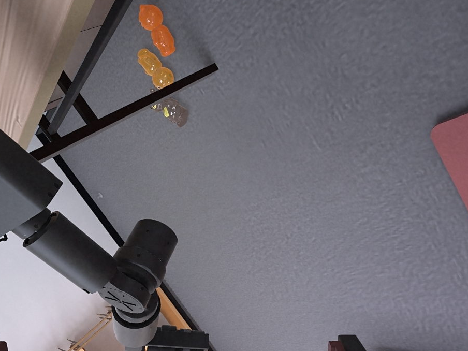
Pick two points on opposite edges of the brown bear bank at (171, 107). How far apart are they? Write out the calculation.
Physical span ≈ 7.9 cm
Edge pixels: (166, 117), (177, 100)
Apparent span = √((177 − 166)² + (117 − 100)²) = 20 px
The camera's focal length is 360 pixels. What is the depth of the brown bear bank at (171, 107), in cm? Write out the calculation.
Distance = focal length × physical span ÷ apparent span = 360 × 7.9 ÷ 20 = 142.2 cm
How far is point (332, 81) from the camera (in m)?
0.977
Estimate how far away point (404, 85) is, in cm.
87.5
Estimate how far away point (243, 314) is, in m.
2.013
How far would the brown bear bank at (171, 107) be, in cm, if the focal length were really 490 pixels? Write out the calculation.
Distance = focal length × physical span ÷ apparent span = 490 × 7.9 ÷ 20 = 193.6 cm
